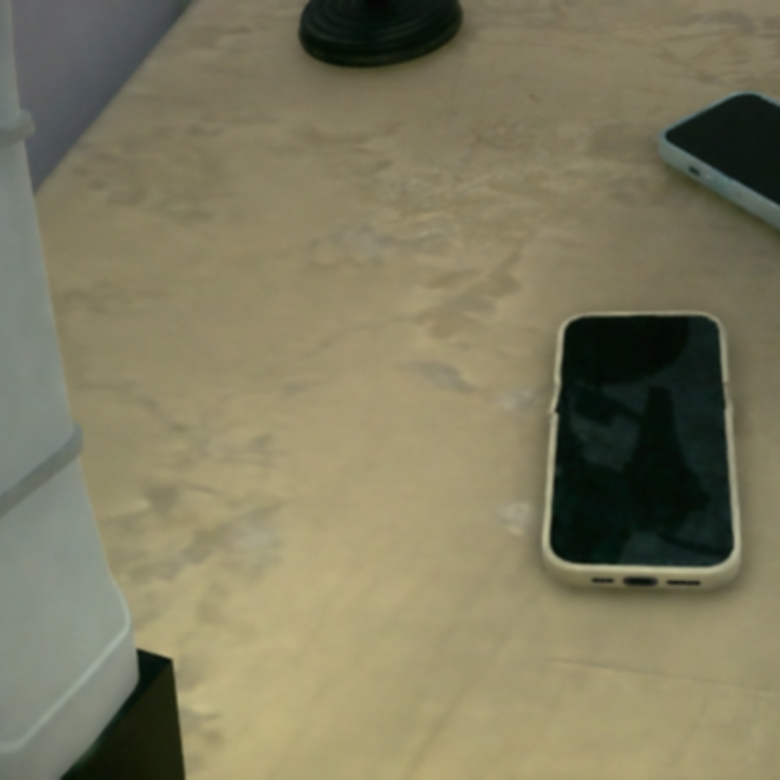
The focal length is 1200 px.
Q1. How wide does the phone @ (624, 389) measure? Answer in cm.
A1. The phone @ (624, 389): about 7 centimetres.

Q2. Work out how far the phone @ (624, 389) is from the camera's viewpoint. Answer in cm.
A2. It's about 52 centimetres away.

